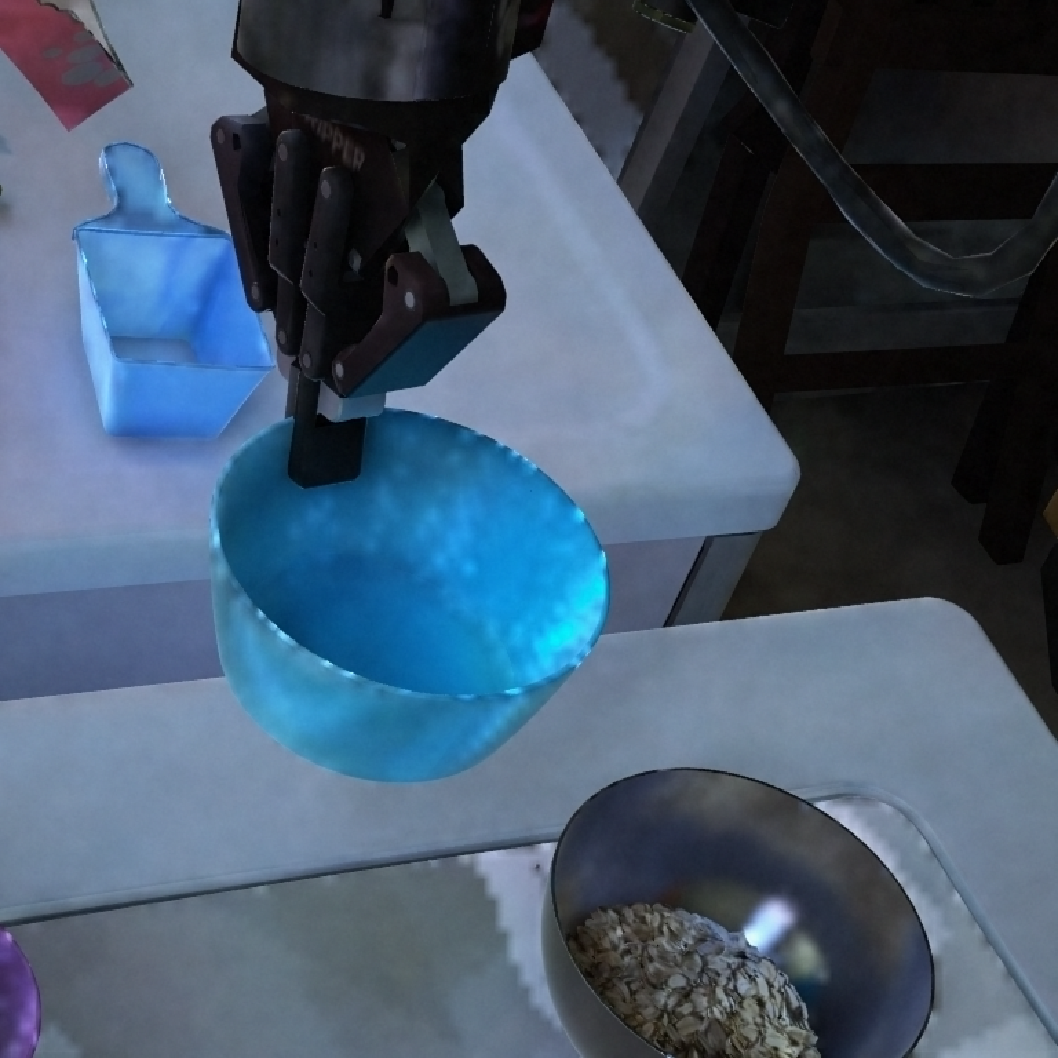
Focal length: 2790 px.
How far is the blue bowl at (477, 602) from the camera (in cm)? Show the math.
Physical span ≈ 11.7 cm
Edges: (213, 612), (608, 577)
Span in pixels = sqrt((608 - 213)^2 + (612 - 577)^2) = 397 px
Depth = focal length * physical span / span in pixels = 2790 * 11.7 / 397 = 82.2 cm
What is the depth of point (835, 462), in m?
2.61
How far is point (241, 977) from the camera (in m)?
0.83
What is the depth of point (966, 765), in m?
1.00
